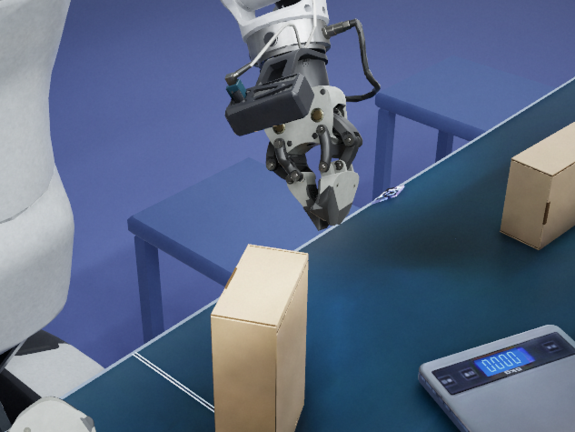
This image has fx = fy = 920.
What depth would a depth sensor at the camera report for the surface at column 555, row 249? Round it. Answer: 117cm
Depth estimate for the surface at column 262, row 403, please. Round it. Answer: 79cm
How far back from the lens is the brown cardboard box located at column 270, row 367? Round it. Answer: 77cm
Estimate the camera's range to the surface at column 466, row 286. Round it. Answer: 110cm
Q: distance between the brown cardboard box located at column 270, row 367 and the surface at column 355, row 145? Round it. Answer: 21cm
